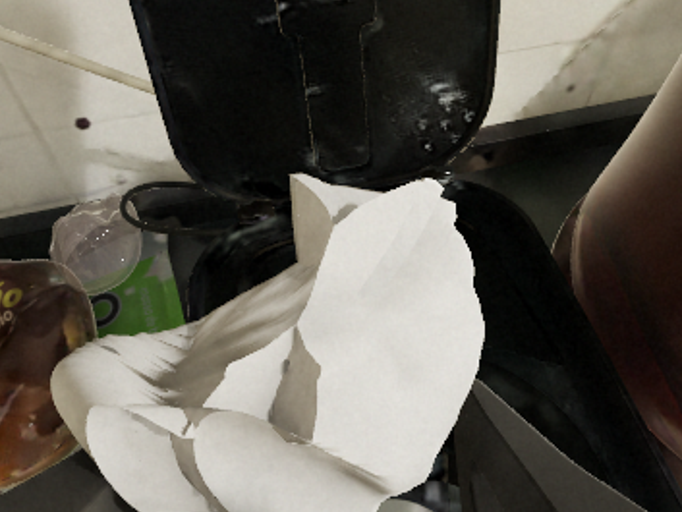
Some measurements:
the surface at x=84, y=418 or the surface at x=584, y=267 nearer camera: surface at x=84, y=418
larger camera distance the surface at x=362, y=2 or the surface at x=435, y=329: surface at x=362, y=2
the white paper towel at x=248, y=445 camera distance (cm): 6.7
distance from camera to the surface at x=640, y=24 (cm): 51.7
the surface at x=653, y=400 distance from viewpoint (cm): 24.5
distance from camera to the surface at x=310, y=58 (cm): 21.1
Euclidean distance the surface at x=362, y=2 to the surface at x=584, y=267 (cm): 15.7
